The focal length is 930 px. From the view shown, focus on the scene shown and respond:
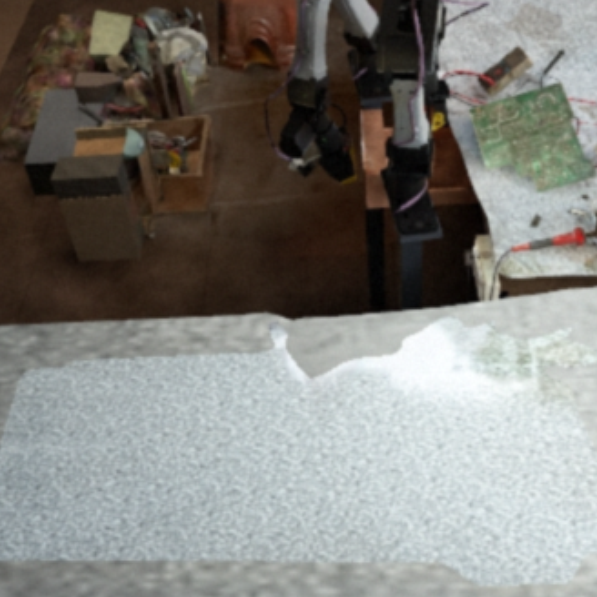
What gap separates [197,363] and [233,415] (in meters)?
0.137

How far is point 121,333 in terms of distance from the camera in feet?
5.482

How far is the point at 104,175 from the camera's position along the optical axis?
2.646m

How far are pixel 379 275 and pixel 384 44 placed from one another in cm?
115.4

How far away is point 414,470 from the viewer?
1.421m

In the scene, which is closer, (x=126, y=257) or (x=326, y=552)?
(x=326, y=552)

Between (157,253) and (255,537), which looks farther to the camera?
(157,253)

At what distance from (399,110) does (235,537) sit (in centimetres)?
77.0

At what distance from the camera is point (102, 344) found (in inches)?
65.15

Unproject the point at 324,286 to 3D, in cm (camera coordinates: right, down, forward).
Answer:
(7.7, -3.6, 274.9)

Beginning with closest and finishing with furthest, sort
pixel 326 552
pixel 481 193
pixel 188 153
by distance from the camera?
1. pixel 326 552
2. pixel 481 193
3. pixel 188 153

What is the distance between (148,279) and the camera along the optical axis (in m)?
2.828

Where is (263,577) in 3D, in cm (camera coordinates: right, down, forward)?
(-5.1, 39.4, 132.5)

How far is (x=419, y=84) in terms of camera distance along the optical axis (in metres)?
1.510

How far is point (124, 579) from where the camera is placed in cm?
133.7

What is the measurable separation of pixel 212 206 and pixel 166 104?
435mm

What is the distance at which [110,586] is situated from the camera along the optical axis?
1.330 meters
